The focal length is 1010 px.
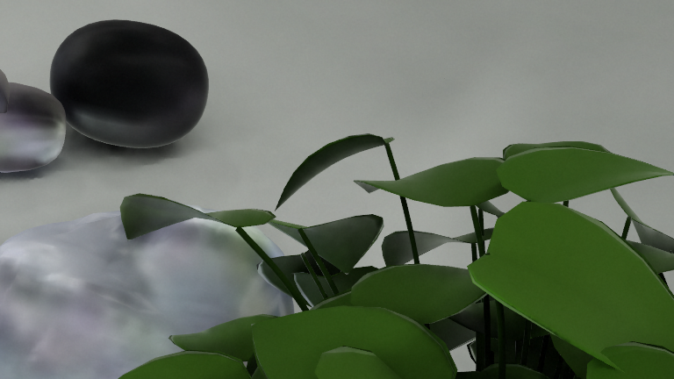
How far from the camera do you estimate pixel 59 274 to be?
593 mm

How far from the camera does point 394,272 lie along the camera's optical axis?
0.357 m

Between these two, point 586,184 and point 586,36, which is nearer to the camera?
point 586,184

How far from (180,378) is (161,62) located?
434mm

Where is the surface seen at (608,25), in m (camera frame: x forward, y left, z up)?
(1.143, -0.308, 0.186)

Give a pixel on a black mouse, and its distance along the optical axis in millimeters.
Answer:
(102, 96), 736 millimeters

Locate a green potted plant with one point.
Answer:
[564, 289]

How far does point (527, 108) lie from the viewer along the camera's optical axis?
3.137ft

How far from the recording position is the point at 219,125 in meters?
0.842

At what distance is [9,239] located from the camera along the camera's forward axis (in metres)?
0.625

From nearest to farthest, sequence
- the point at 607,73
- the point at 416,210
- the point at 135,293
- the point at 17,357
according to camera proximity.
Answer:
the point at 17,357
the point at 135,293
the point at 416,210
the point at 607,73

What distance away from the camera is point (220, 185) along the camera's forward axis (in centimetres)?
77.4

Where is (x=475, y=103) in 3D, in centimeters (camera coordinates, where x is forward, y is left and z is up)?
(94.6, -13.0, 8.0)

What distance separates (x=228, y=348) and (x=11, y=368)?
169 mm

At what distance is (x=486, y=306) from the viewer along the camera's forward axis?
0.358m

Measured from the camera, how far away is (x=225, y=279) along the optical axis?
24.11 inches

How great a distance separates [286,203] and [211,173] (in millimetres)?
65

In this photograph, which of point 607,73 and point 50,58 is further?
point 607,73

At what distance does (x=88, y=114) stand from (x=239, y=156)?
0.127 m
